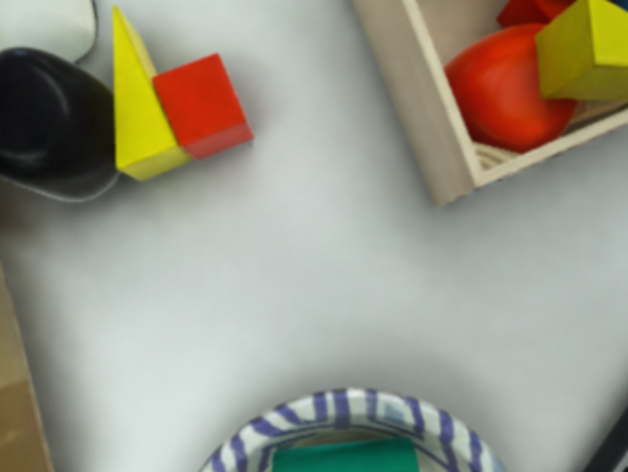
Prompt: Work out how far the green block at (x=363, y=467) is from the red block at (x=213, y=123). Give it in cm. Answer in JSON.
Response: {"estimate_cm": 15.2}

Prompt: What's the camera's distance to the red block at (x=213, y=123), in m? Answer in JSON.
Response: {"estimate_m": 0.213}

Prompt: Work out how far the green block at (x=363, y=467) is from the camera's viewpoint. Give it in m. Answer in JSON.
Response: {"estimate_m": 0.196}

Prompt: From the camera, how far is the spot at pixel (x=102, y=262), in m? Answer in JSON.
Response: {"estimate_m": 0.239}

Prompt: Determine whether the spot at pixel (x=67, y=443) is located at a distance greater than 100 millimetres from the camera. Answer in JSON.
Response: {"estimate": true}

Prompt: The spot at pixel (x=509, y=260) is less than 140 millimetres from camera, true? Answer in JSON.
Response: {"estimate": false}

